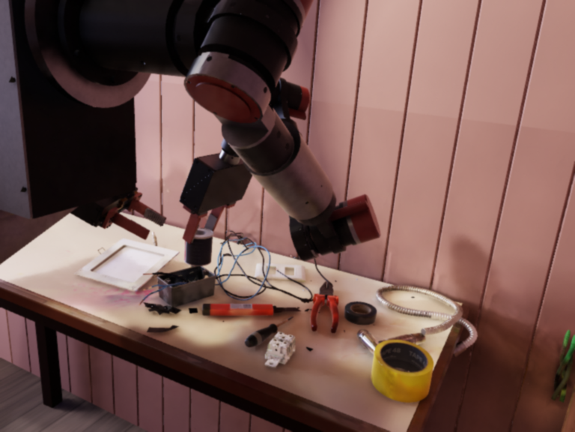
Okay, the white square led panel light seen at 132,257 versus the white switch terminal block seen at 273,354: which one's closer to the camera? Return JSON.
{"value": "white switch terminal block"}
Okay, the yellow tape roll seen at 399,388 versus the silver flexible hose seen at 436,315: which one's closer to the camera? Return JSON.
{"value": "yellow tape roll"}
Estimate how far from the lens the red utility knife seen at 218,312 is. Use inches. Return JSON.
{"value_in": 40.5}
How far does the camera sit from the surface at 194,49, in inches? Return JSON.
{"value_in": 18.2}
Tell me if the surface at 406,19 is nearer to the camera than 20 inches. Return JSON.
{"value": false}
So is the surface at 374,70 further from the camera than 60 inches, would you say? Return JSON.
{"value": false}
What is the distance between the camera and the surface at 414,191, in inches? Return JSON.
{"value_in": 45.0}
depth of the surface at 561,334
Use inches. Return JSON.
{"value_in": 42.2}
